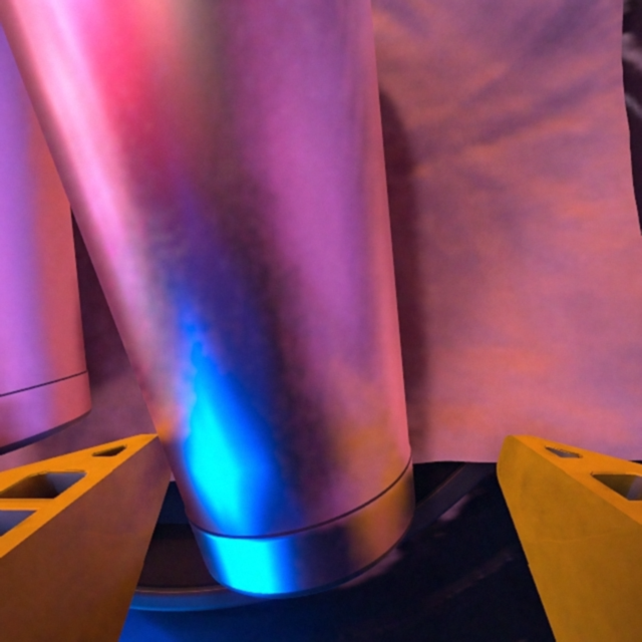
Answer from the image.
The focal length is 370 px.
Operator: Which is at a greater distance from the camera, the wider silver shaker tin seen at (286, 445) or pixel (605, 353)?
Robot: pixel (605, 353)
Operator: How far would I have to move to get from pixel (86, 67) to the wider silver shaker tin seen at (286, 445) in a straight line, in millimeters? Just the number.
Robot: 72
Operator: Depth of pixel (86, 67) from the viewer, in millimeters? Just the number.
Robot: 59
